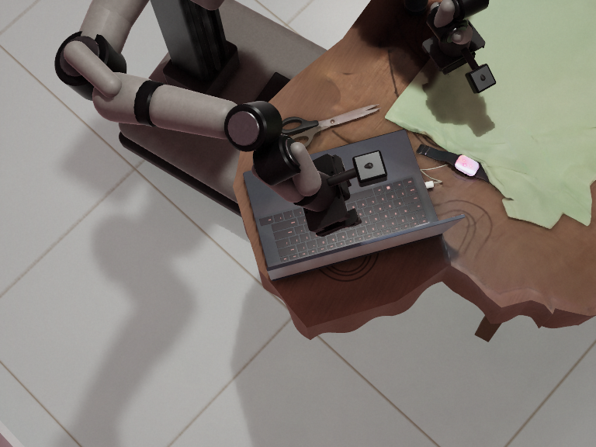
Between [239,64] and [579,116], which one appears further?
[239,64]

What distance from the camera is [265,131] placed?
4.019ft

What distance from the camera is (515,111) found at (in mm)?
1807

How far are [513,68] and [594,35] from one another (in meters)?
0.18

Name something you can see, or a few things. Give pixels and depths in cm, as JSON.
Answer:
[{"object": "large scissors", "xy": [314, 125], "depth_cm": 180.1}, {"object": "smartwatch", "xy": [477, 171], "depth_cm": 175.1}]

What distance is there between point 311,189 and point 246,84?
114.1 cm

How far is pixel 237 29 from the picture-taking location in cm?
243.1

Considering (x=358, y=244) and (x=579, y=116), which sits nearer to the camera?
(x=358, y=244)

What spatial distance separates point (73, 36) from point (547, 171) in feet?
3.01

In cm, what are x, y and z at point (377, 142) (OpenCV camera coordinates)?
(15.2, -15.5, 177.2)

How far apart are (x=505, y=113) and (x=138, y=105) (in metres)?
0.81

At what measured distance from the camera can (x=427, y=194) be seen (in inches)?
67.56

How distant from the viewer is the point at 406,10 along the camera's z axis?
6.208ft

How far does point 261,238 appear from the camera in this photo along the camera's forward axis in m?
1.71

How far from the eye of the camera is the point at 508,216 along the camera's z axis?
1.69 m

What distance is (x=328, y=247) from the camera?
5.535ft

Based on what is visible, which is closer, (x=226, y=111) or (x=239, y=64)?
(x=226, y=111)

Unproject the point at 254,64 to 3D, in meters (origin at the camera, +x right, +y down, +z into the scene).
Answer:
(-0.111, -0.410, 2.395)
